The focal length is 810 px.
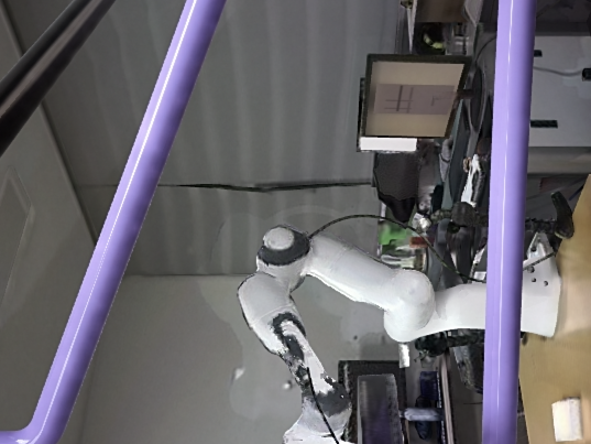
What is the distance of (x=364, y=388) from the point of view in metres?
0.157

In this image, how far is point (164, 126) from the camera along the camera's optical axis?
0.500 feet

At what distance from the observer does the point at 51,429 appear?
16.2cm

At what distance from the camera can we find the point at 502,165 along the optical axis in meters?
0.153

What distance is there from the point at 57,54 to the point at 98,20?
3.62 inches

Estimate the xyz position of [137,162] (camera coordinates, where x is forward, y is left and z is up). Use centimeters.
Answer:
(15.4, 3.0, 1.1)

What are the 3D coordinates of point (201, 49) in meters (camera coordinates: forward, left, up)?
(0.151, 0.017, 0.032)

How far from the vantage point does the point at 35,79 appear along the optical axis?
15.93 inches

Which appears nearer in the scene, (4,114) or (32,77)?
(4,114)

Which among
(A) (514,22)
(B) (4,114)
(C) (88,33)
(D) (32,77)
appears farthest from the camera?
(C) (88,33)

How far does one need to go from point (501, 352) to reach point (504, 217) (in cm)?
2.7

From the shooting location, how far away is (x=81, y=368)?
0.161m

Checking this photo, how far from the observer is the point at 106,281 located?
15.7 centimetres

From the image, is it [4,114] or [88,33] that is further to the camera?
[88,33]

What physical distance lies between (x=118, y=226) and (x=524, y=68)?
0.268 ft

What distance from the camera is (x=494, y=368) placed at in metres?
0.159

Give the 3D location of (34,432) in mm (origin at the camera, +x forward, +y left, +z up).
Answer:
(163, 52, -42)

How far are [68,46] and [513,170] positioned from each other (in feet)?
1.181

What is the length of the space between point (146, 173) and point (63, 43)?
0.328 metres

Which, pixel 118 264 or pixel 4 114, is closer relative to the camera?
pixel 118 264

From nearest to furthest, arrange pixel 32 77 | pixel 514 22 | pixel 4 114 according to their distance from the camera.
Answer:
pixel 514 22 → pixel 4 114 → pixel 32 77

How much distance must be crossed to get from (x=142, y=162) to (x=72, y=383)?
47 millimetres

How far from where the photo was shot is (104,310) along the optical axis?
15.9 centimetres
